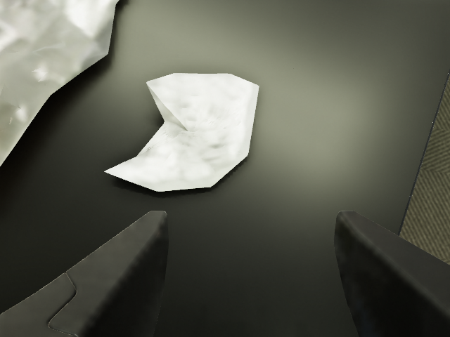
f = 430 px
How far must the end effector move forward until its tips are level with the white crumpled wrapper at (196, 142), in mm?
~123 millimetres
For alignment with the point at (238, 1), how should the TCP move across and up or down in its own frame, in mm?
right: 1 millimetre / up: 45 millimetres
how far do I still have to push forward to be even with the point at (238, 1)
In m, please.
~0.179 metres
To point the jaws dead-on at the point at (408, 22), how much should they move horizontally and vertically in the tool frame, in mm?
right: 101 millimetres / up: 34 millimetres
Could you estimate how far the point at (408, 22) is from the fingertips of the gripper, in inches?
~7.9 inches
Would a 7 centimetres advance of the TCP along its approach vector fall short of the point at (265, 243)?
yes
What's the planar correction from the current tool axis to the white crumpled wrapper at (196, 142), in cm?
left: 2.2 centimetres / down: 2.2 centimetres
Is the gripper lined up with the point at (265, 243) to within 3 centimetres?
no
